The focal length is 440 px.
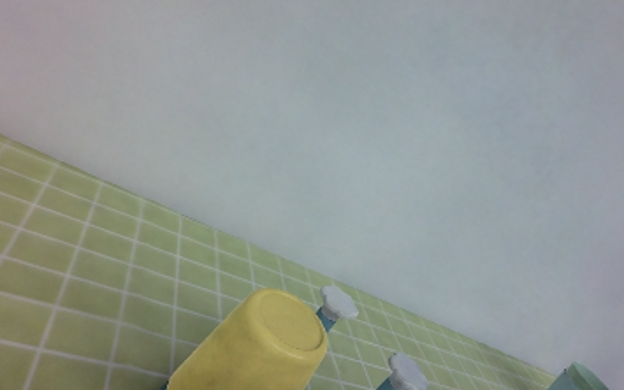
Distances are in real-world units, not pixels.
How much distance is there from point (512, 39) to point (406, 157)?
0.188 m

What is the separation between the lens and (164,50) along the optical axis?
46.2 cm

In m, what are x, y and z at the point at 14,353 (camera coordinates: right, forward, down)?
(-0.195, 0.292, 0.105)

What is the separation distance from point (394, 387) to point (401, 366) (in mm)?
15

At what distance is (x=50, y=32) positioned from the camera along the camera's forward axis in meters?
0.437

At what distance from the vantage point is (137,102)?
48.2cm

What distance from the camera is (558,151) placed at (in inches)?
24.13

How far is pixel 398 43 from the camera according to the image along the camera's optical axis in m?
0.499

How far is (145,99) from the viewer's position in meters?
0.482

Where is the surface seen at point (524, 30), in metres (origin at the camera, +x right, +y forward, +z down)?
(0.256, 0.518, -0.197)

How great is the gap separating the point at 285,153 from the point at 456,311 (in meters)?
0.427

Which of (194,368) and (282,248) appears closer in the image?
(194,368)

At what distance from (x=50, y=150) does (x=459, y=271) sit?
0.589 meters

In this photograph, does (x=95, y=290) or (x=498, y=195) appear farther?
(x=498, y=195)

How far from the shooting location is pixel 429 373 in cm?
59.0

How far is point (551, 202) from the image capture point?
2.156ft

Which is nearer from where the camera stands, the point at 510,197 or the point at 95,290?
the point at 95,290
